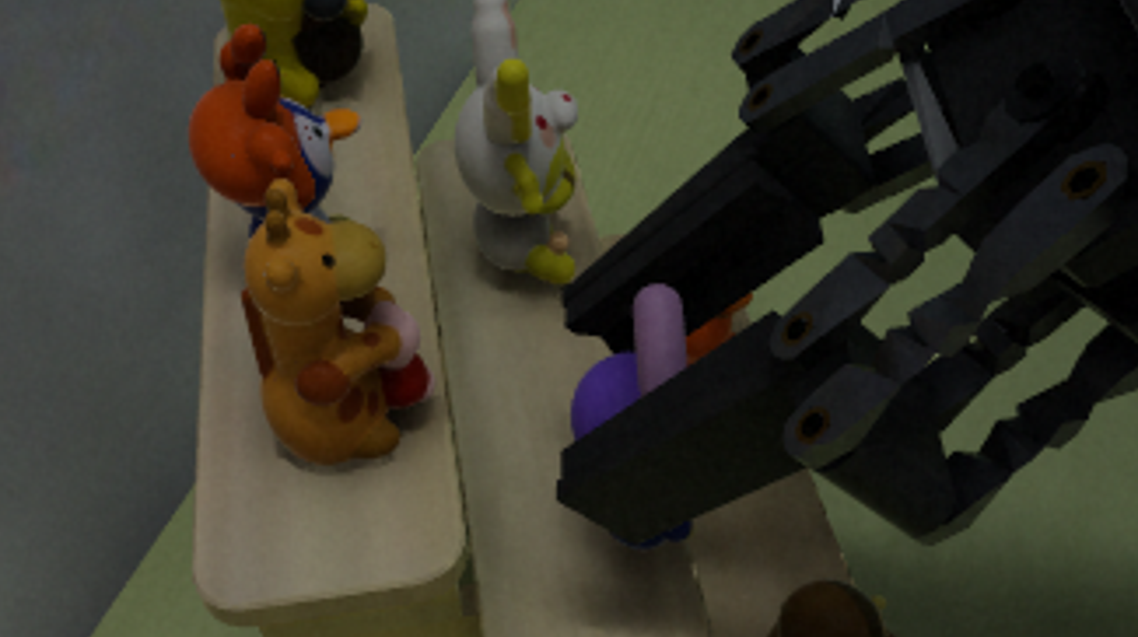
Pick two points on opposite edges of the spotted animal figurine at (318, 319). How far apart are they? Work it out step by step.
Real size ~ 2.8 cm
Edge pixels: (248, 333), (399, 305)
Apparent size = sqrt((399 - 248)**2 + (333 - 305)**2) = 154 px
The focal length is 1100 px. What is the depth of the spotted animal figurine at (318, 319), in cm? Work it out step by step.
Depth = focal length * real size / apparent size = 1100 * 2.8 / 154 = 20.0 cm
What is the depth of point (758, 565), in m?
0.316
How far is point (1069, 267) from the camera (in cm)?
14.5
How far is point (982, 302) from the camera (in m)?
0.148
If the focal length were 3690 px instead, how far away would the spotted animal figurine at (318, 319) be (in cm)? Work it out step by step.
Depth = focal length * real size / apparent size = 3690 * 2.8 / 154 = 67.1 cm
